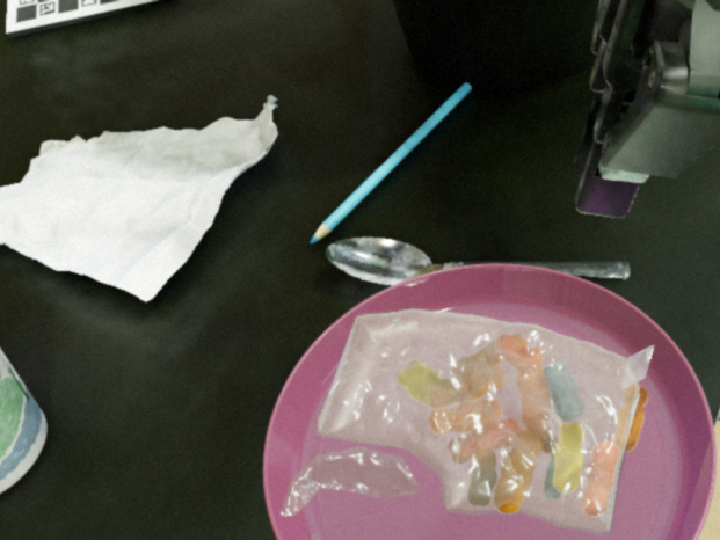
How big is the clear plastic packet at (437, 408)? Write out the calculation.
Actual size ≈ 13.3 cm
Edges: (329, 390), (637, 442)
Apparent size = √((637 - 329)² + (442 - 390)²) = 312 px
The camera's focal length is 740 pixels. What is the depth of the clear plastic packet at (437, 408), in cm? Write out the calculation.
Depth = focal length · actual size / apparent size = 740 · 13.3 / 312 = 31.5 cm
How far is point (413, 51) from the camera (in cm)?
54.9
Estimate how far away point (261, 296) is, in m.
0.415
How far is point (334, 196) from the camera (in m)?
0.466
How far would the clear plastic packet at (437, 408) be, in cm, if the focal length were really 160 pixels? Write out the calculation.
Depth = focal length · actual size / apparent size = 160 · 13.3 / 312 = 6.8 cm
